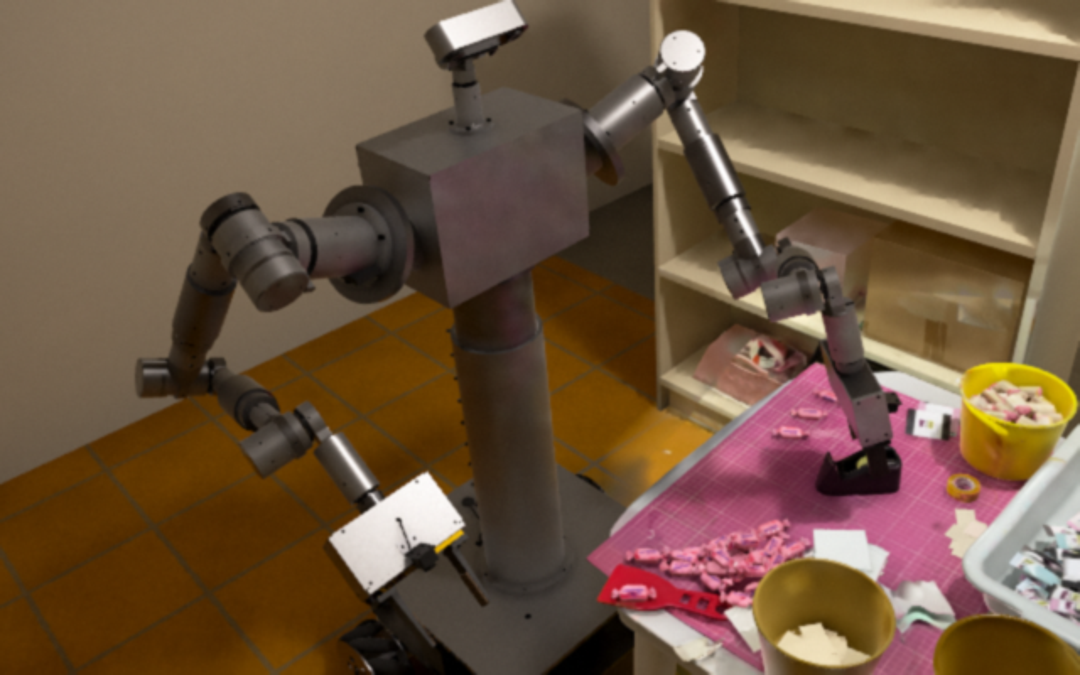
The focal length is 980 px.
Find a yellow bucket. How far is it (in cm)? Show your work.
Position in the image: (1003, 453)
Endpoints: (1018, 364), (1018, 480)
Span in the image = 480 - 364 = 116 px
Real span ≈ 17.8 cm
Distance = focal length × real span / span in the image = 980 × 17.8 / 116 = 150.4 cm
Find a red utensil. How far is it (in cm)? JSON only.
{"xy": [620, 574], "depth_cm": 135.4}
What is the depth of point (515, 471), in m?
1.736
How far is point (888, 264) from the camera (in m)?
2.096
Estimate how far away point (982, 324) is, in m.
1.993
